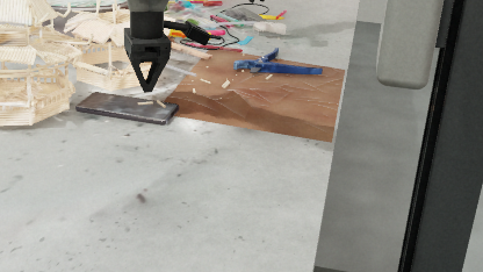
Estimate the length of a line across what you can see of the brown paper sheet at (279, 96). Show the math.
Actual span ≈ 32.0 cm
Endpoints: (183, 80), (338, 106)
Span in the image = √((338 − 183)² + (106 − 80)²) = 157 px
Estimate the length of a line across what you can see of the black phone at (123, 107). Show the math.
Actual span ≈ 17.3 cm
Endpoints: (80, 101), (173, 115)
Span in the image = √((173 − 80)² + (115 − 101)²) = 94 px
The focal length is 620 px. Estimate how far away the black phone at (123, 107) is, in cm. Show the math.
Distance from the camera = focal length × actual span ÷ span in the image = 620 × 17.3 ÷ 94 = 114.1 cm
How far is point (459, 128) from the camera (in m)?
1.140
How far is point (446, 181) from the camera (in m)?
1.182
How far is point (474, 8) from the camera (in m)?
1.060
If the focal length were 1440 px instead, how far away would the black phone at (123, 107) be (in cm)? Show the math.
Distance from the camera = focal length × actual span ÷ span in the image = 1440 × 17.3 ÷ 94 = 265.0 cm
